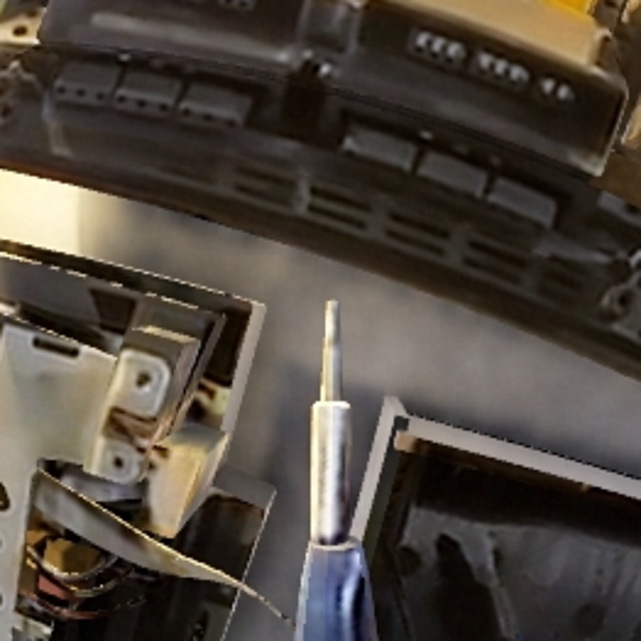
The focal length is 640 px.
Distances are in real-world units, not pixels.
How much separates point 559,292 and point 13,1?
4.63 inches

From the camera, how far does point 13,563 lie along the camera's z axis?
116 mm

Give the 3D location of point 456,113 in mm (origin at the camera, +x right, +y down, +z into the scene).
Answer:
(21, -34, 98)

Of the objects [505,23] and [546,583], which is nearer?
[505,23]

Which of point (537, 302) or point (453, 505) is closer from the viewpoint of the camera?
point (537, 302)

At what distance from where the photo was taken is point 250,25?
0.10 metres

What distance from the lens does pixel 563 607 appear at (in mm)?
145

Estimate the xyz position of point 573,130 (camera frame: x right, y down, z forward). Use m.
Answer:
(0.040, -0.033, 0.097)

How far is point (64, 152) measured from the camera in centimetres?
11.0

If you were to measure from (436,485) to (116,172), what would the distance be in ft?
0.33

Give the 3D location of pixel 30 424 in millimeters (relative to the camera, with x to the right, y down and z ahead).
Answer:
(-57, 18, 115)

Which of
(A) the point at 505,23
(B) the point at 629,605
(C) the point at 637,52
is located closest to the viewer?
(A) the point at 505,23

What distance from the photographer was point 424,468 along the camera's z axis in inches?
5.78

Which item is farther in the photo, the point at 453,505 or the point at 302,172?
the point at 453,505

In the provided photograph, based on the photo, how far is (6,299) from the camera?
0.407 feet

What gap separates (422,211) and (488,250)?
0.01 meters

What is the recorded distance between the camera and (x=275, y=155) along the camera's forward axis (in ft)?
0.35

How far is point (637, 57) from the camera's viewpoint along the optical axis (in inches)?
4.77

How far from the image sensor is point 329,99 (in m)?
0.10

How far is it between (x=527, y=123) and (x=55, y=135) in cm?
8.1

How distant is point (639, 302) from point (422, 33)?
5.9 cm

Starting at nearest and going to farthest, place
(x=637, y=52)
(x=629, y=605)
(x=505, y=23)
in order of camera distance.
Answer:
(x=505, y=23), (x=637, y=52), (x=629, y=605)

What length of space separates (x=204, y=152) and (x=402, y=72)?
3.5cm
